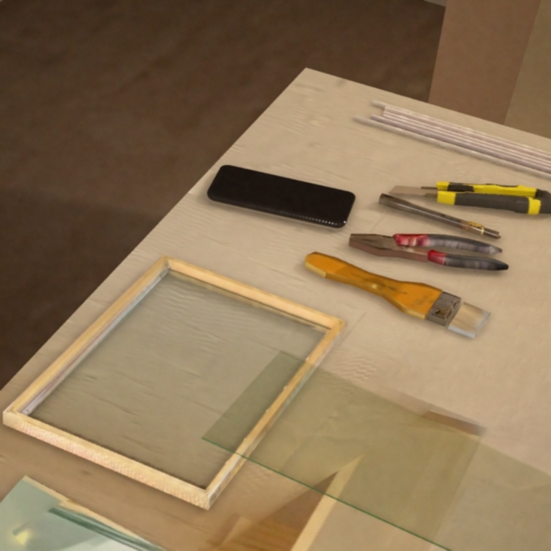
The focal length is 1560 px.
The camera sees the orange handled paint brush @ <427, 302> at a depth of 1.71 metres.
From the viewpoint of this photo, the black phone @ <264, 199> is 1.85 metres away.
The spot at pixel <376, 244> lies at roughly 1.79 metres from the camera.
